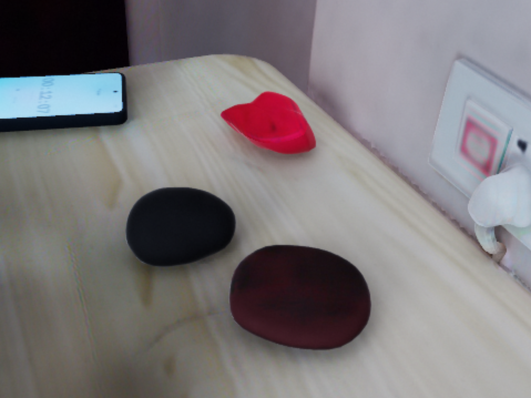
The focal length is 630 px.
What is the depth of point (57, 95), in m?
0.494
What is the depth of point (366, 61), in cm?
47.1
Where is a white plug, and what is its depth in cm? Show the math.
Position in the image: (494, 194)
Edges: (502, 171), (502, 224)
Size in pixels = 224 − 171 = 53 px
Actual size ≈ 2.9 cm
Distance = focal length × actual size / size in pixels = 630 × 2.9 / 53 = 34.5 cm
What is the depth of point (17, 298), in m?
0.335
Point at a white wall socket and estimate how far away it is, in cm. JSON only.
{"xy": [460, 152], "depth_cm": 38.4}
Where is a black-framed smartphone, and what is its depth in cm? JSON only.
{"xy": [82, 91], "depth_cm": 50.2}
